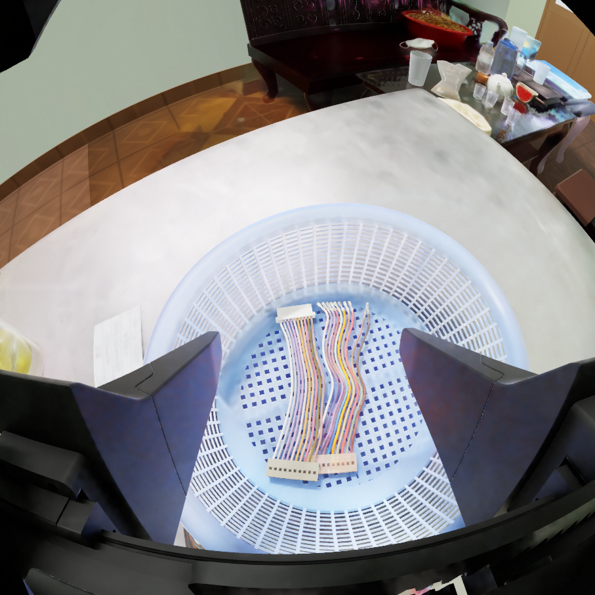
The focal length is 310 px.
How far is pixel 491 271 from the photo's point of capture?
0.656 ft

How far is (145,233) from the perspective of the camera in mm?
221

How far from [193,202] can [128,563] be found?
9.46 inches

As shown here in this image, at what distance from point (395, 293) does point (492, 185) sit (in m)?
0.167

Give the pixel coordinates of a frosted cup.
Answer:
(418,63)

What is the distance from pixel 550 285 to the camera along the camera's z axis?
0.194 metres

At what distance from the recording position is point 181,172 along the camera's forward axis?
251 mm

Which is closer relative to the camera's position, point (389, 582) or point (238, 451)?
point (389, 582)

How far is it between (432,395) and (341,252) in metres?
0.111

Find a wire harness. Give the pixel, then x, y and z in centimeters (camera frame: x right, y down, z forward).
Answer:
(278,464), at (-0.9, 8.4, 14.2)

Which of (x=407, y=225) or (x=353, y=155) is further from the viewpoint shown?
(x=353, y=155)

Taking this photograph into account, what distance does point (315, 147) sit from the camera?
0.259 meters

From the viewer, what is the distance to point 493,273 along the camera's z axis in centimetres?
19.9

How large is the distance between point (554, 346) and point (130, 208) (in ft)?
1.155

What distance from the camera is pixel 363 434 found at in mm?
154

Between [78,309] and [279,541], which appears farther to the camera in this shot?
[78,309]

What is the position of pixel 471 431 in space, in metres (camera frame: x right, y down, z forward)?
(0.045, 0.035, 0.068)

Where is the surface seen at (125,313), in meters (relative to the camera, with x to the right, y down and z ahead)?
(-0.116, 0.011, 0.190)

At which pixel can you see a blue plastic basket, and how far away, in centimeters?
(439, 243), 15.6 centimeters

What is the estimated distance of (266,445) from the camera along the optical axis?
0.153 metres
